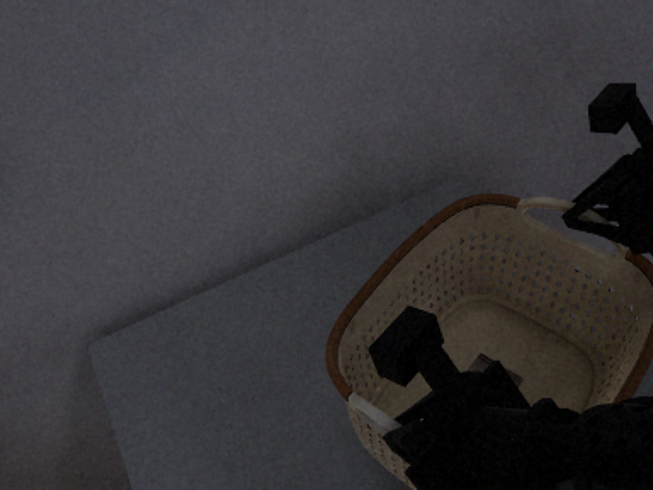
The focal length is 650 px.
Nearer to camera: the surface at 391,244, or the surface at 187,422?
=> surface at 187,422
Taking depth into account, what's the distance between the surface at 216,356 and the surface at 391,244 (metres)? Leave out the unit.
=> 0.287
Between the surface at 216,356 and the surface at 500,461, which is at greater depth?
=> surface at 216,356
